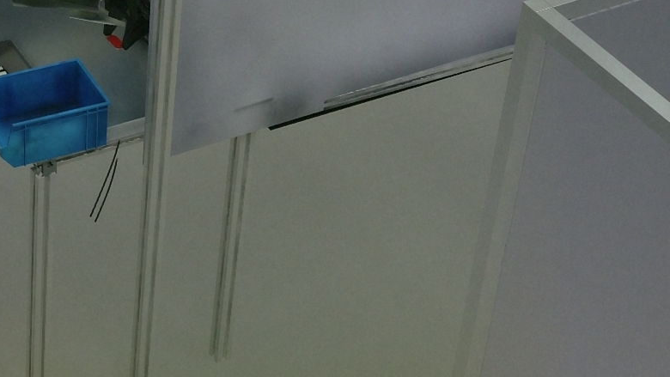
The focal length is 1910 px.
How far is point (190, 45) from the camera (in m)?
3.826
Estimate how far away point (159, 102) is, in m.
3.806
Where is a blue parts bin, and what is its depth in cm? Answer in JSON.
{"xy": [6, 104], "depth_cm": 389.7}
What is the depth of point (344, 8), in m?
3.994
